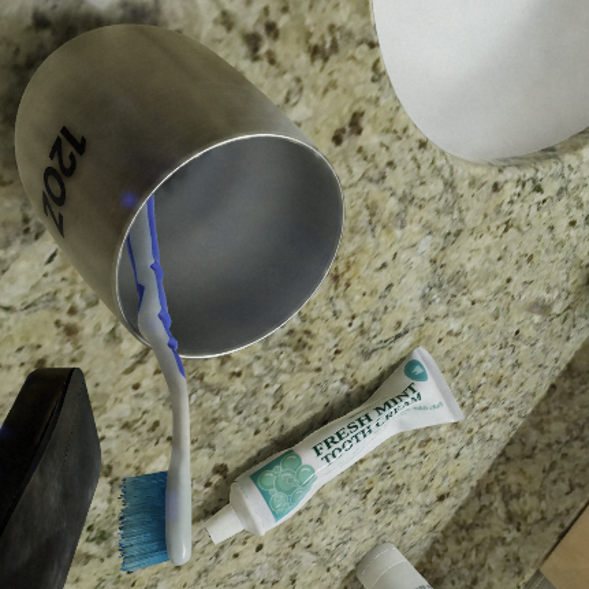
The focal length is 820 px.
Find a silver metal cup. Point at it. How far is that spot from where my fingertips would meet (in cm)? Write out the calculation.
Where the fingertips would meet: pixel (367, 356), depth ≈ 14.0 cm
Silver metal cup: pixel (253, 172), depth ≈ 31.5 cm
Ahead = object depth - fingertip depth = 31.5 - 14.0 = 17.5 cm
Right of the fingertips ≈ -4.2 cm
Down from the fingertips ≈ -4.3 cm
Straight-line distance = √(ahead² + right² + down²) = √(17.5² + (-4.2)² + (-4.3)²) = 18.5 cm
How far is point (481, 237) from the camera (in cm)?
50.7
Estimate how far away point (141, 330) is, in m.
0.23
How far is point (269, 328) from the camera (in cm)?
27.4
